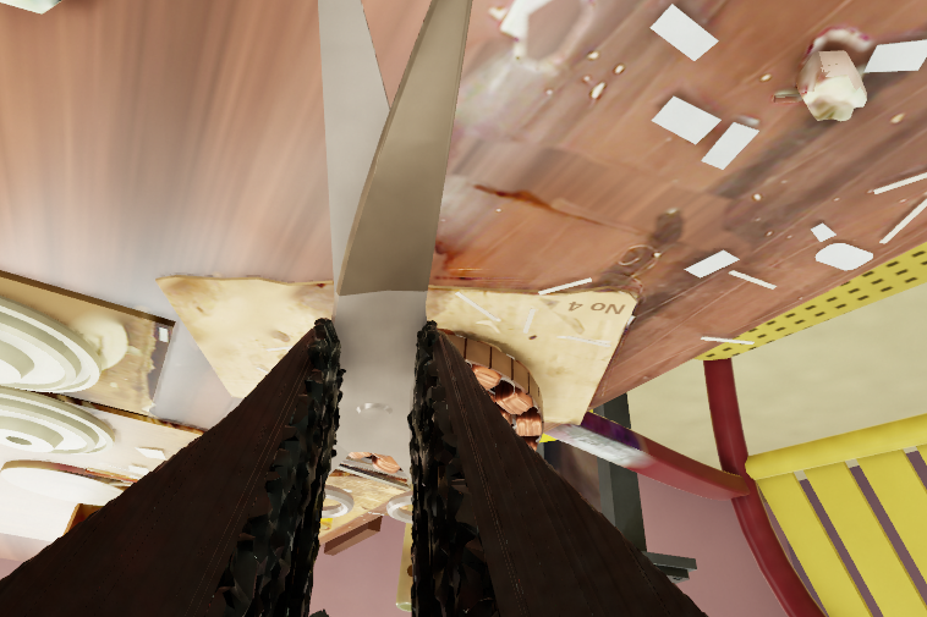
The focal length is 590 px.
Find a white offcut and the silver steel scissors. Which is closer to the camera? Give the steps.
White offcut: pixel (744, 136), depth ≈ 20.1 cm
Silver steel scissors: pixel (383, 251), depth ≈ 7.7 cm
Comparison: 7.7 < 20.1
Closer: silver steel scissors
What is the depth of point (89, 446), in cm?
49.7
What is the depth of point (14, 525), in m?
0.897
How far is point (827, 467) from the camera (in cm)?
76.4
